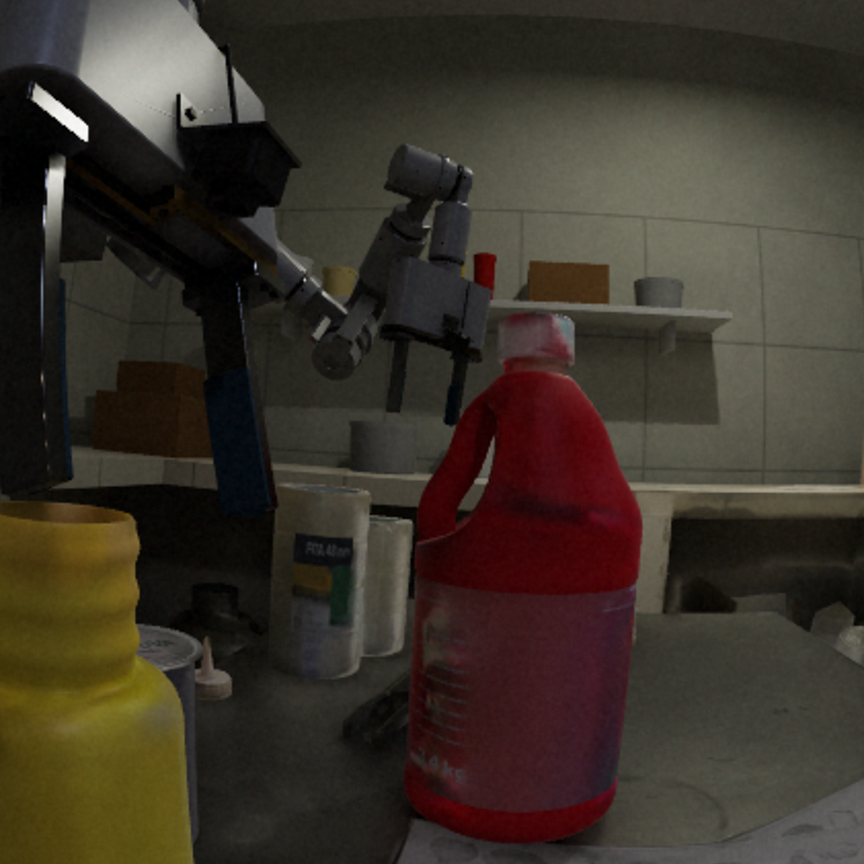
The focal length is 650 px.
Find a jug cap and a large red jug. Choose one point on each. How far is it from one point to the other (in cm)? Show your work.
Jug cap: pixel (526, 335), depth ≈ 37.4 cm
Large red jug: pixel (565, 633), depth ≈ 30.7 cm
Gap in the image plane ≈ 15.3 cm
Depth gap = 37.4 - 30.7 = 6.7 cm
Distance = sqrt(gap in the image plane^2 + depth gap^2) = sqrt(15.3^2 + 6.7^2) = 16.7 cm
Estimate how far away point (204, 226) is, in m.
0.22
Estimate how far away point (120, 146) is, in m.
0.18
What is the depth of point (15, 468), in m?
0.13
